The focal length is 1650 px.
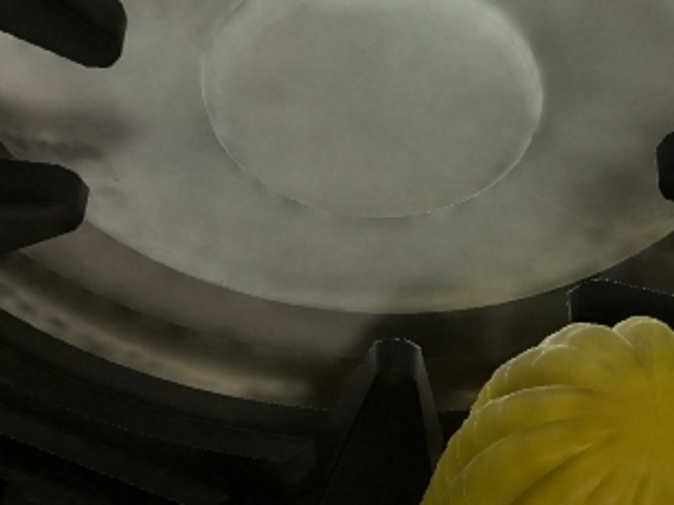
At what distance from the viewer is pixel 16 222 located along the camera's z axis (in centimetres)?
15.0

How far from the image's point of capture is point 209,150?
161mm

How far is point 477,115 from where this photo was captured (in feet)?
0.494

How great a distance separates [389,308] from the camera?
0.183 m

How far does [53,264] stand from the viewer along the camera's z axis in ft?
0.608

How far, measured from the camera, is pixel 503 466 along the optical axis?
0.444ft

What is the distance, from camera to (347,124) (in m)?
0.152

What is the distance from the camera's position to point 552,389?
0.135 meters

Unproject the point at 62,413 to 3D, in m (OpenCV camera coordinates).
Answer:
(-0.031, 0.019, 0.193)

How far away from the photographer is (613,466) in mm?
131

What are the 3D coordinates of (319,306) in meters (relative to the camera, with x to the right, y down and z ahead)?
(-0.002, 0.006, 0.185)

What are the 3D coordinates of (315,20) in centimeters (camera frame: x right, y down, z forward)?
(-0.2, -2.0, 14.3)
